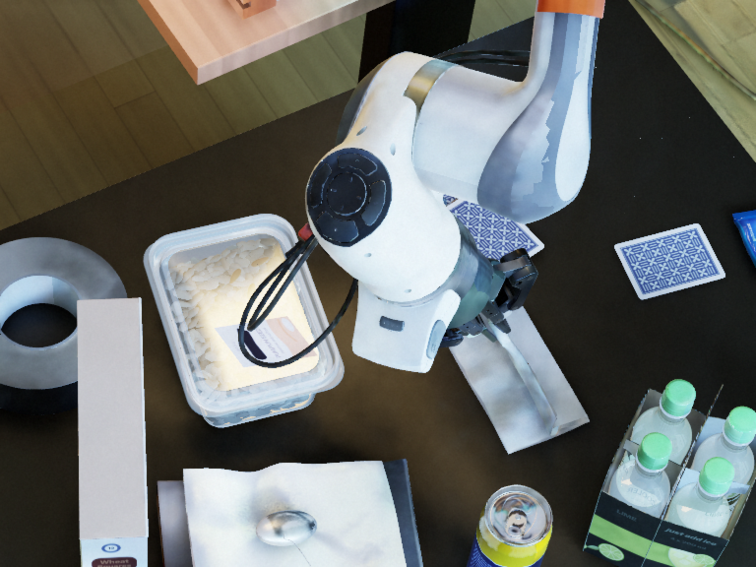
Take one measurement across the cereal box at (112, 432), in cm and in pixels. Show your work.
Real span ≈ 4.7 cm
Edges: (78, 433), (144, 432)
Span in the image = sqrt((144 - 78)^2 + (433 - 432)^2) = 66 px
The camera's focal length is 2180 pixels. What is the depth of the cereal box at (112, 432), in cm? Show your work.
Distance = focal length * real span / span in the image = 2180 * 4.7 / 66 = 155.2 cm
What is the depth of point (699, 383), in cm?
194.6
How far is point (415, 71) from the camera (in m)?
1.626
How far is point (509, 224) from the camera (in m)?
2.008
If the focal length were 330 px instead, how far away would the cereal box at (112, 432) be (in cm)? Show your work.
Distance = focal length * real span / span in the image = 330 * 4.7 / 66 = 23.5 cm
